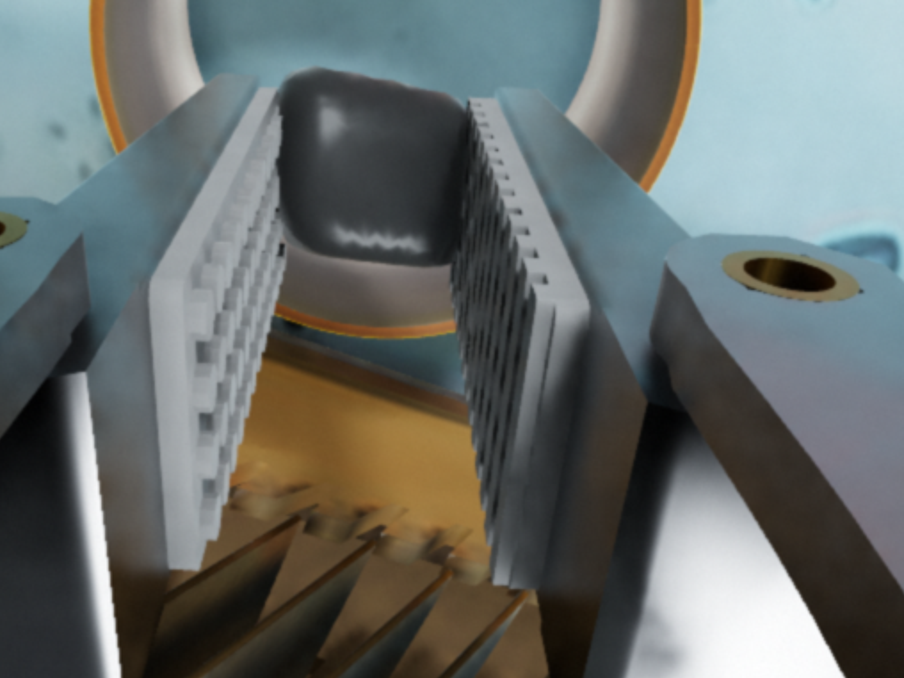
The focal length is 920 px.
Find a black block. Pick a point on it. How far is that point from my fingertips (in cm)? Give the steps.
Where the fingertips would meet: at (371, 196), depth ≈ 10.2 cm
Black block: at (387, 159), depth ≈ 9.4 cm
Forward = object depth - fingertip depth = 9.4 - 10.2 = -0.8 cm
Right of the fingertips ≈ 0.1 cm
Down from the fingertips ≈ -0.2 cm
Distance = sqrt(forward^2 + right^2 + down^2) = sqrt((-0.8)^2 + 0.1^2 + (-0.2)^2) = 0.8 cm
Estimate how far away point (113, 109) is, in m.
0.138
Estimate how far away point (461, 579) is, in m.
0.172
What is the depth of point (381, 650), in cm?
15.1
